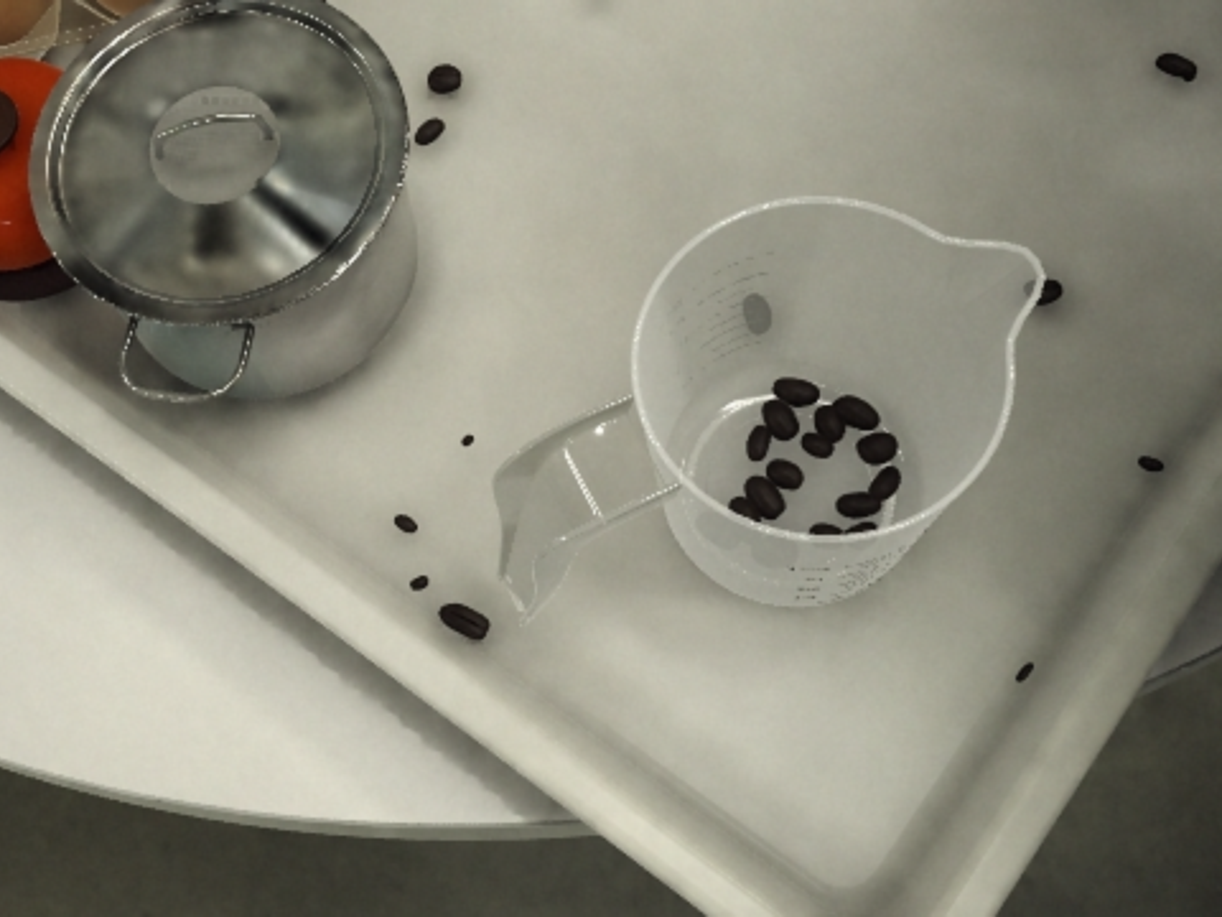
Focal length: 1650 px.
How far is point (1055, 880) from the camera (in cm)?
107.9
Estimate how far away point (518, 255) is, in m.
0.48
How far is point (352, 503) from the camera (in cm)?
46.0
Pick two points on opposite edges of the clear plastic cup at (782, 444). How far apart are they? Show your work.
Physical size ≈ 7.9 cm
Edges: (636, 323), (908, 548)
Size in pixels = √((908 − 636)² + (548 − 323)²) = 353 px
